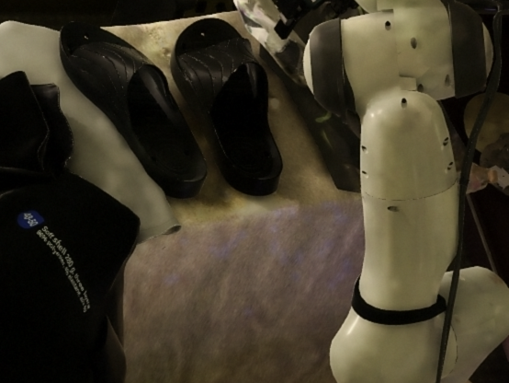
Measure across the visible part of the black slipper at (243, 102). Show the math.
Physical size ≈ 10.3 cm
Edges: (199, 125), (268, 90)
Size in the image = √((268 - 199)² + (125 - 90)²) = 77 px
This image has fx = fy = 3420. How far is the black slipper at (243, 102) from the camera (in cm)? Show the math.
Depth = focal length · physical size / size in the image = 3420 · 10.3 / 77 = 457.5 cm
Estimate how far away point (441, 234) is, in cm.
392.0
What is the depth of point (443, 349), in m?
3.946
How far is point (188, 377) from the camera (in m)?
4.644
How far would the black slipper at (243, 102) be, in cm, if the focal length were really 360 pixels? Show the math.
Depth = focal length · physical size / size in the image = 360 · 10.3 / 77 = 48.2 cm
